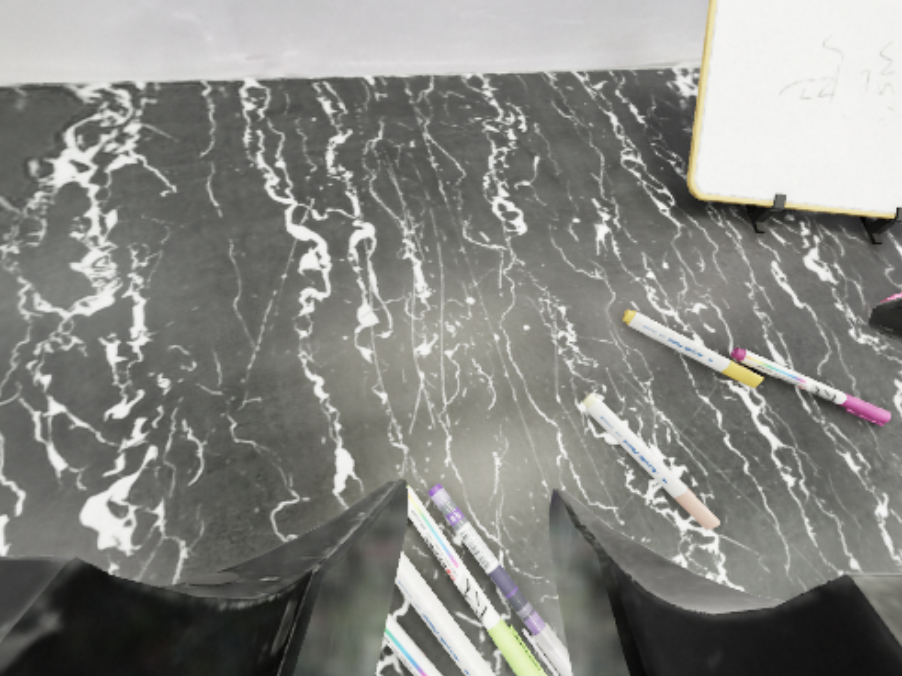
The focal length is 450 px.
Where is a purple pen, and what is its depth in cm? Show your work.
Position in the image: (487, 557)
Endpoints: (433, 488), (540, 631)
Span in the image = sqrt((540 - 433)**2 + (631 - 488)**2) = 179 px
Actual span ~ 10.3 cm
Distance = focal length * actual span / span in the image = 450 * 10.3 / 179 = 25.9 cm
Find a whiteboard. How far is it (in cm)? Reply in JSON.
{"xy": [803, 72], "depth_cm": 41.8}
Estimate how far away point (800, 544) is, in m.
0.33
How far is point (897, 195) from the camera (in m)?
0.46
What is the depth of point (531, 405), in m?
0.33
